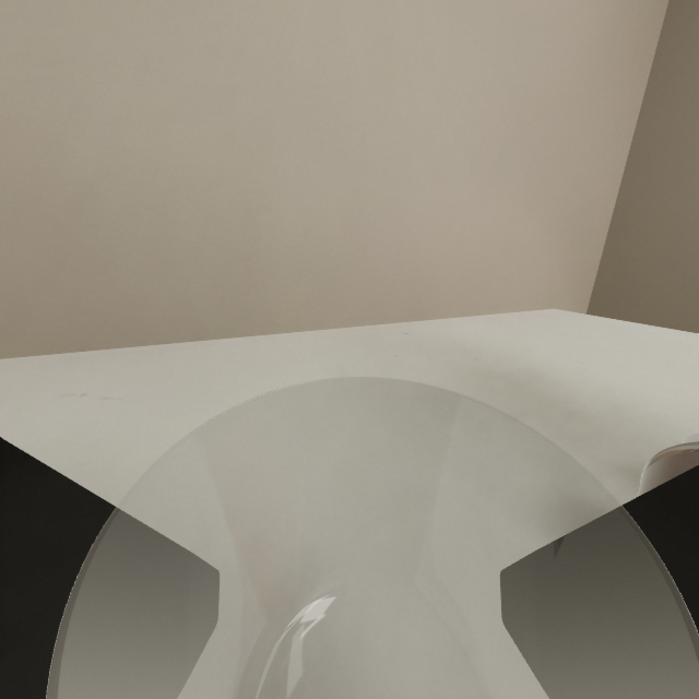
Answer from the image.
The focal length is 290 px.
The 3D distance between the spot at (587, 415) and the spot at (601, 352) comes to 25.2 centimeters.
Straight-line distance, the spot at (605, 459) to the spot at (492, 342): 30.5 centimeters.
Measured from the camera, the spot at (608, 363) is 40.7 centimeters away.
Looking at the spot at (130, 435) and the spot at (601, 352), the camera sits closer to the spot at (130, 435).
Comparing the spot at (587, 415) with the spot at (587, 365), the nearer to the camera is the spot at (587, 415).
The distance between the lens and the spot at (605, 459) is 21.6 centimeters.
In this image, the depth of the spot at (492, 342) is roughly 50.0 centimeters.
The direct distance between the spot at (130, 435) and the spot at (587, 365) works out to 53.5 centimeters.
